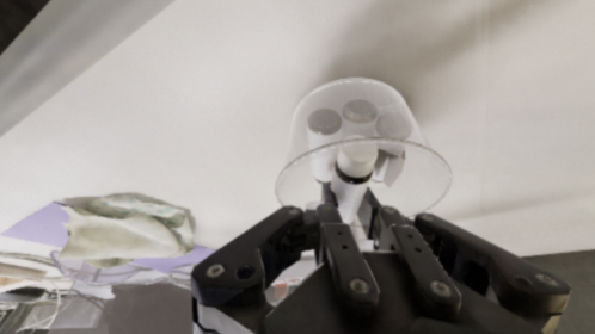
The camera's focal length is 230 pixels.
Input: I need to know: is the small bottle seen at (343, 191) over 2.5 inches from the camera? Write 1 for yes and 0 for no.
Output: 1
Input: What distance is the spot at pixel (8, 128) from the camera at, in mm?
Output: 237 millimetres
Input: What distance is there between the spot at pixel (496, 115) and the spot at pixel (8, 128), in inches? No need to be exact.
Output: 17 inches
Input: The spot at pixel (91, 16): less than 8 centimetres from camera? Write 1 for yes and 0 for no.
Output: 0
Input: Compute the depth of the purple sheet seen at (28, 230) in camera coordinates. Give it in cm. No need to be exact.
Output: 47 centimetres
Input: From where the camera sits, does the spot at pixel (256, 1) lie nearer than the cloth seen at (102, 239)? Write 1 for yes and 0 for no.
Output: 1
